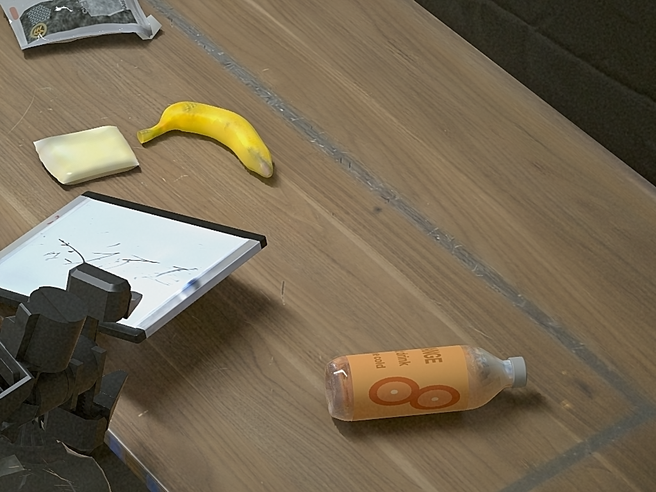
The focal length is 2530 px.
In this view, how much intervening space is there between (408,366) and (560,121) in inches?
20.92

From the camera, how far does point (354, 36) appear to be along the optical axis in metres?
3.16

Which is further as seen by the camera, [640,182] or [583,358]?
[640,182]

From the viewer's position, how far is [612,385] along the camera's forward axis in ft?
8.95

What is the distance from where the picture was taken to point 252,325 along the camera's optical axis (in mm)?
2774

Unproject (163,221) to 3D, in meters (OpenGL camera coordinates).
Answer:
(-0.183, 0.027, -2.813)

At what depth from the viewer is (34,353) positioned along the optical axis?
2.38 meters

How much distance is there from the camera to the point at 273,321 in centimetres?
277.9

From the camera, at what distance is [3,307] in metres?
2.78

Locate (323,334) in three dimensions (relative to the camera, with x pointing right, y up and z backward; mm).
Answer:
(-5, -97, -2767)

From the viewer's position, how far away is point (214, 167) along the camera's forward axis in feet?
9.73

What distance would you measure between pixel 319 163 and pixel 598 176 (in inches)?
12.90

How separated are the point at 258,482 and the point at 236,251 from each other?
26.6 cm

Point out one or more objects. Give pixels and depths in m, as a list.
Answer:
- yellow banana (211, 122): 2.982 m
- orange bottle (349, 396): 2.627 m

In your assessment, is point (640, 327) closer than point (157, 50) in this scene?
Yes

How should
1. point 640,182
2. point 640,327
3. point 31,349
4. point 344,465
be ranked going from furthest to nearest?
point 640,182 > point 640,327 > point 344,465 > point 31,349

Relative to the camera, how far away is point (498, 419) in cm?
268.3

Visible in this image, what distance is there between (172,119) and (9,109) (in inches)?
7.92
